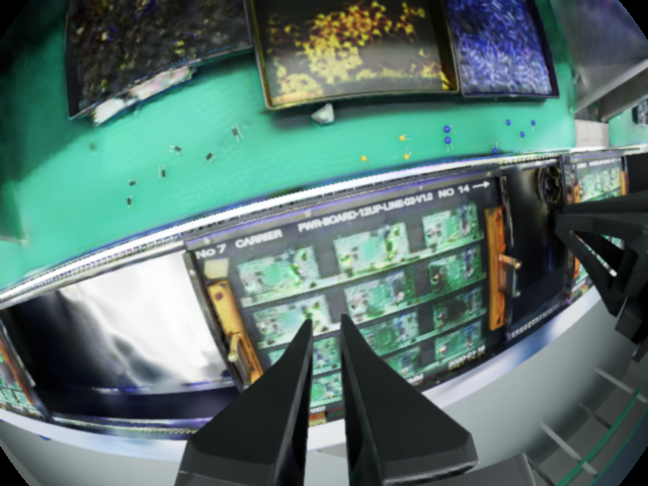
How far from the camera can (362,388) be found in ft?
0.182

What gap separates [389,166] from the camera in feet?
0.717

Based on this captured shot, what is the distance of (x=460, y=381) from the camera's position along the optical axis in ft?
0.879

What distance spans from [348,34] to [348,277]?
209 millimetres

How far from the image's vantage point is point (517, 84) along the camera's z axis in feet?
0.643

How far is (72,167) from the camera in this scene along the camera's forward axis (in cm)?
15.9

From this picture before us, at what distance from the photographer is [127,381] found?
329 mm

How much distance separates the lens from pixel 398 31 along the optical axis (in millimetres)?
169

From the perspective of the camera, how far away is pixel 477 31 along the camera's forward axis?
0.170m

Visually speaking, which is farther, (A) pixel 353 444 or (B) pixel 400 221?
(B) pixel 400 221

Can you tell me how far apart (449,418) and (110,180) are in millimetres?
268

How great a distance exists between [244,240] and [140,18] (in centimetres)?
22.3

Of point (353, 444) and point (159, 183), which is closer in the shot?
point (353, 444)

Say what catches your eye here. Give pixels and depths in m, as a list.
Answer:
- black board rack [455, 189]: 0.231 m

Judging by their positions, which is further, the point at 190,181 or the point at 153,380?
the point at 153,380

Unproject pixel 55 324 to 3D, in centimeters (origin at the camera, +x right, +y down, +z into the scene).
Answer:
(-50.8, 15.4, 29.3)

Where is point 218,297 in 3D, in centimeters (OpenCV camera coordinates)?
(-9.1, 4.6, 21.0)

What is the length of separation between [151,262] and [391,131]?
336 millimetres
